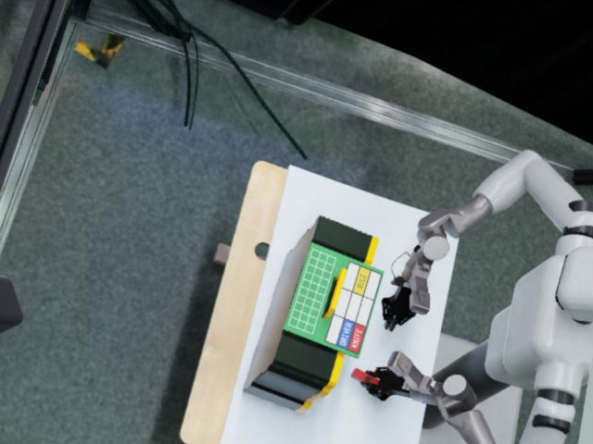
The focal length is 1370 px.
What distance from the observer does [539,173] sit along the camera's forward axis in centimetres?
336.0

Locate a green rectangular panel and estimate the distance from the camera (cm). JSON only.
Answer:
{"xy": [359, 288], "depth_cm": 323.7}

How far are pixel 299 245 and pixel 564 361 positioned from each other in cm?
74.0

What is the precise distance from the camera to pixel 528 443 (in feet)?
9.931

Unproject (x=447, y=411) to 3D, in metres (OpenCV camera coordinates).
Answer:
(0.363, 0.454, 3.280)

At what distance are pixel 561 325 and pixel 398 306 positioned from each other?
50.8 centimetres

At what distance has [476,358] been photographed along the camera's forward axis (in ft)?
11.346

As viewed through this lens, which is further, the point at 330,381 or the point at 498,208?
the point at 498,208

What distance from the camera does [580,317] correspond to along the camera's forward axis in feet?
9.590

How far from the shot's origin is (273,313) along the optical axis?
11.107 feet

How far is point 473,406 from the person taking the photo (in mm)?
3301

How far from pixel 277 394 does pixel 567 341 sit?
72.2 centimetres

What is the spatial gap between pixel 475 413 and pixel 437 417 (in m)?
0.557

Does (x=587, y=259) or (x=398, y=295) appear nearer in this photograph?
(x=587, y=259)

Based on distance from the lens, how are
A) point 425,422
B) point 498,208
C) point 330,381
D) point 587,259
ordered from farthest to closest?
point 425,422 > point 498,208 > point 330,381 > point 587,259

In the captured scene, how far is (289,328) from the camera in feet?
10.342

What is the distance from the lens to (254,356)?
341.6cm

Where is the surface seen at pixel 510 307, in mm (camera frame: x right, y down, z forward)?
(514, 205, 3287)
